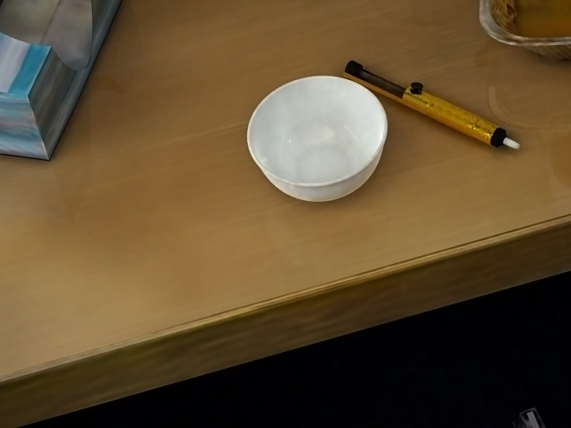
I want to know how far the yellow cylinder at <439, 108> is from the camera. About 1.95 meters
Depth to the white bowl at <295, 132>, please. About 1.96 meters
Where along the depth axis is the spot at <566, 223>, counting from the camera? About 1.89 meters
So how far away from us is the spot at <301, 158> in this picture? About 1.95 meters
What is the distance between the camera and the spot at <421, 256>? About 1.88 meters
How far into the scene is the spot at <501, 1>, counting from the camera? About 2.00 meters
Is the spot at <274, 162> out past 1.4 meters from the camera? Yes
